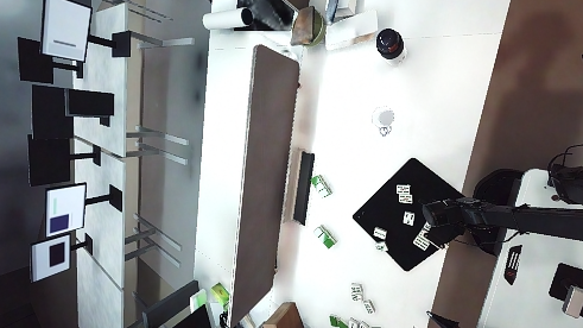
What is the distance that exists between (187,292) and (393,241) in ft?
4.759

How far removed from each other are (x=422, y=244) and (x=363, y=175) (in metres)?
0.319

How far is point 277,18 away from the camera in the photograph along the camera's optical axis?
110.7 centimetres

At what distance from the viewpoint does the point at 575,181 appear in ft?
1.945

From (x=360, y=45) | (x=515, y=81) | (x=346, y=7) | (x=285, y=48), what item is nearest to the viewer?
(x=346, y=7)

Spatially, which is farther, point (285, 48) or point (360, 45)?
point (285, 48)

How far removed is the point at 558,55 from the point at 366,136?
1120 mm

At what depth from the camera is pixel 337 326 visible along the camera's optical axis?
3.795ft

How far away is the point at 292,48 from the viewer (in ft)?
3.581

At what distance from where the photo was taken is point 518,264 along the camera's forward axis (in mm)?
800

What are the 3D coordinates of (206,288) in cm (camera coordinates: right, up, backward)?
(-62.1, -86.8, -170.2)

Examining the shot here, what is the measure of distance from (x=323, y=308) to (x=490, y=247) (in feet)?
3.083

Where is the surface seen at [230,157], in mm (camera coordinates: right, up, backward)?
(-381, 52, -1408)

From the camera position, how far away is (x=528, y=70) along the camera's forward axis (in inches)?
48.69

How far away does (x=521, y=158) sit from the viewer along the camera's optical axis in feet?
4.305

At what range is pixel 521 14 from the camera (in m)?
1.211

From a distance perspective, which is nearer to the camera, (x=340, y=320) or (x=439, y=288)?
(x=340, y=320)
